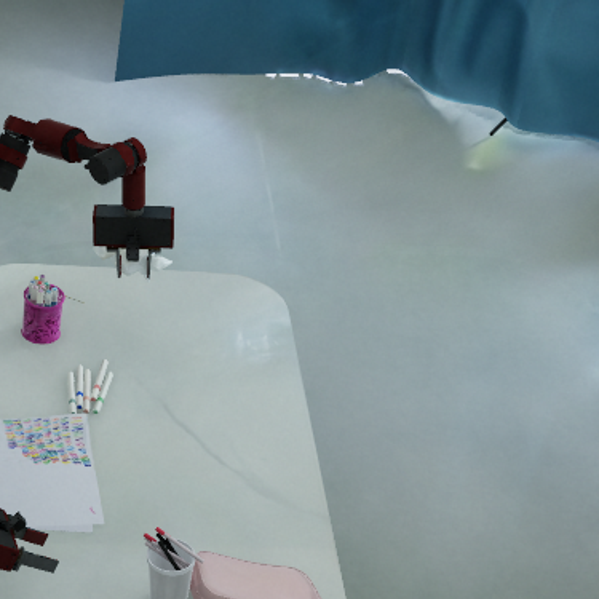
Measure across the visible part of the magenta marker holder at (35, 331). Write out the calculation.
Actual size ~ 7.8 cm
Opposite edges: (24, 312), (61, 315)
Size in the image = sqrt((61 - 24)**2 + (315 - 312)**2) = 37 px
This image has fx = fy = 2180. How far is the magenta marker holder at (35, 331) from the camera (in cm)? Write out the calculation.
Distance = focal length * actual size / size in the image = 2180 * 7.8 / 37 = 459.6 cm
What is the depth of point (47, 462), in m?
4.242
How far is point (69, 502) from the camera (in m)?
4.165
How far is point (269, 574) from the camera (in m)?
4.004
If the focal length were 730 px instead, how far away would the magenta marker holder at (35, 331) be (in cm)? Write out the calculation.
Distance = focal length * actual size / size in the image = 730 * 7.8 / 37 = 153.9 cm
